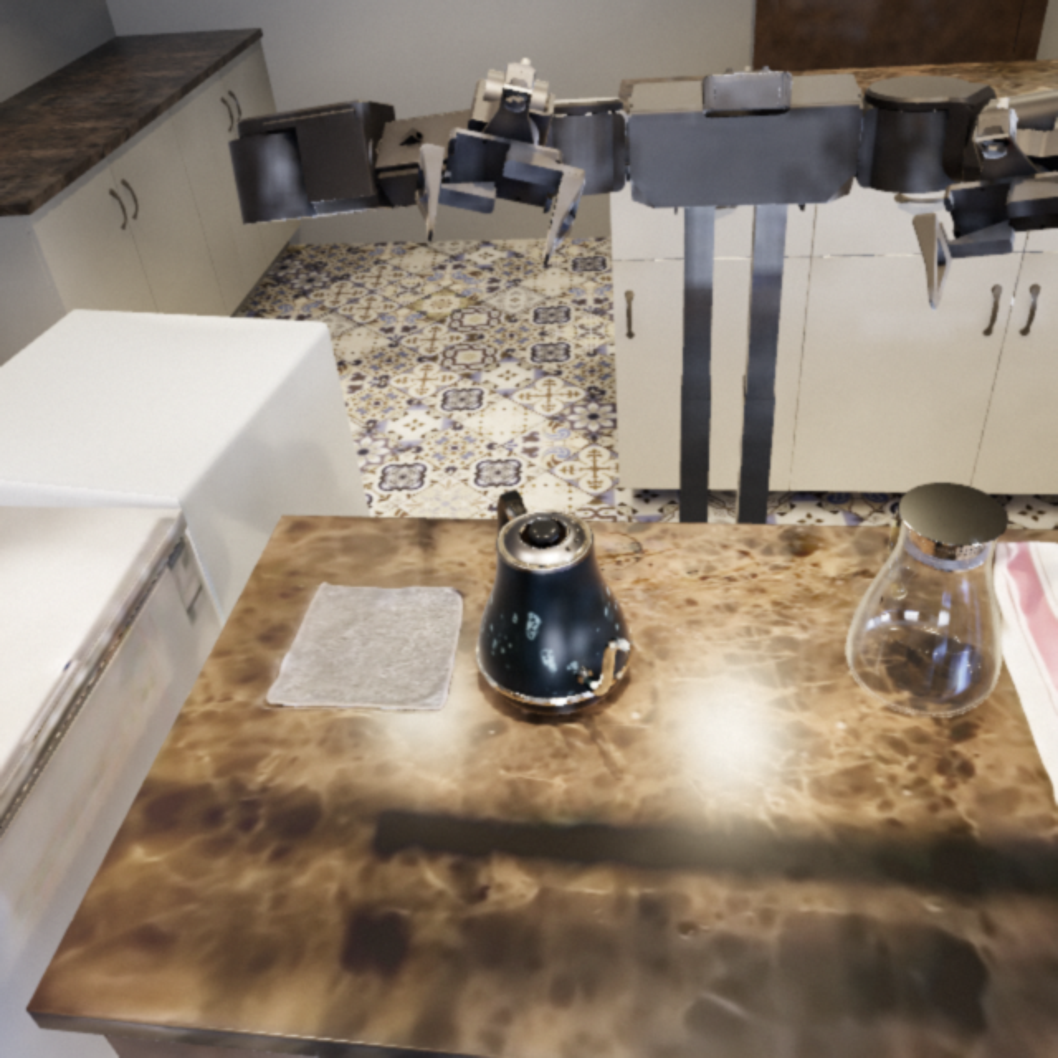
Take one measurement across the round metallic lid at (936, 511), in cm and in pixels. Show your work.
Actual size ≈ 9.0 cm
Edge pixels: (899, 501), (1004, 531)
Size in pixels = √((1004 − 899)² + (531 − 501)²) = 109 px
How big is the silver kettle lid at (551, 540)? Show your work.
Actual size ≈ 7.9 cm
Edge pixels: (502, 540), (586, 540)
Size in pixels = 586 − 502 = 84 px
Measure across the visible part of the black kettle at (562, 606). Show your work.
Actual size ≈ 13.8 cm
Edge pixels: (489, 595), (626, 616)
Size in pixels = √((626 − 489)² + (616 − 595)²) = 139 px
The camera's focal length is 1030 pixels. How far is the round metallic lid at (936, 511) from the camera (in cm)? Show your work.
Distance from the camera = focal length × actual size ÷ size in pixels = 1030 × 9.0 ÷ 109 = 85.0 cm
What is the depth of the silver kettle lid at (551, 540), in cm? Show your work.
Distance from the camera = focal length × actual size ÷ size in pixels = 1030 × 7.9 ÷ 84 = 96.9 cm
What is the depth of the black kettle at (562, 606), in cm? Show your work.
Distance from the camera = focal length × actual size ÷ size in pixels = 1030 × 13.8 ÷ 139 = 102.3 cm
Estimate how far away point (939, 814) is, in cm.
89.6
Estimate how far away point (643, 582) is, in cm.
116.2
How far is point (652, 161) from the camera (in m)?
1.21
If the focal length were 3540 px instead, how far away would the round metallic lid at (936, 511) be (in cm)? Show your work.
Distance from the camera = focal length × actual size ÷ size in pixels = 3540 × 9.0 ÷ 109 = 292.3 cm
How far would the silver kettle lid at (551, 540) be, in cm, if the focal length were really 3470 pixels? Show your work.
Distance from the camera = focal length × actual size ÷ size in pixels = 3470 × 7.9 ÷ 84 = 326.3 cm
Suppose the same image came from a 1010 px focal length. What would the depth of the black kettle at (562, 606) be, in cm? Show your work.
Distance from the camera = focal length × actual size ÷ size in pixels = 1010 × 13.8 ÷ 139 = 100.3 cm
